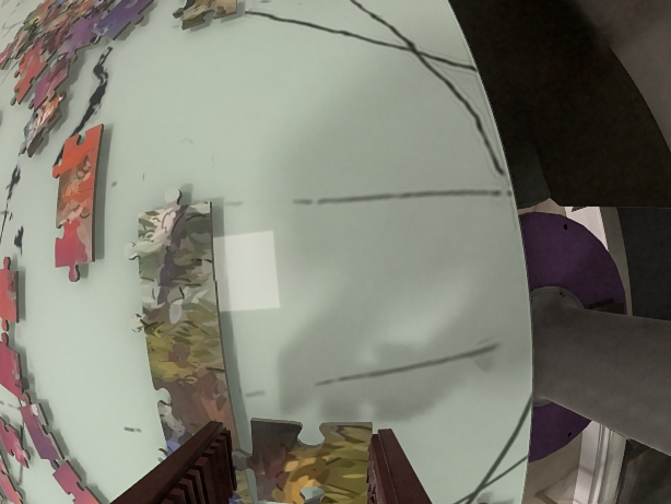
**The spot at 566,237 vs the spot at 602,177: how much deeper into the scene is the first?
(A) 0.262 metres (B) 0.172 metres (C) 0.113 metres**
(A)

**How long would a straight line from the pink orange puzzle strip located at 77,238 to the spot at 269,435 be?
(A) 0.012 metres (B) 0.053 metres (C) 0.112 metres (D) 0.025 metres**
(C)

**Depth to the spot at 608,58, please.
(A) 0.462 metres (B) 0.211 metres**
(B)

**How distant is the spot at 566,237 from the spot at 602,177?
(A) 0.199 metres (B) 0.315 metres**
(B)

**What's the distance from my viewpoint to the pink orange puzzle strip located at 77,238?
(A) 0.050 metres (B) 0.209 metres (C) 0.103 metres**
(C)

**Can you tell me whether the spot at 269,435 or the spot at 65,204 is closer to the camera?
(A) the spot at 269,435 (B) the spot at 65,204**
(A)

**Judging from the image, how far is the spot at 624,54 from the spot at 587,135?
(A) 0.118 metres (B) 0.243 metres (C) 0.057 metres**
(A)

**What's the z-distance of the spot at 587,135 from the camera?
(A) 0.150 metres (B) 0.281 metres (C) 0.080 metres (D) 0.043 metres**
(B)

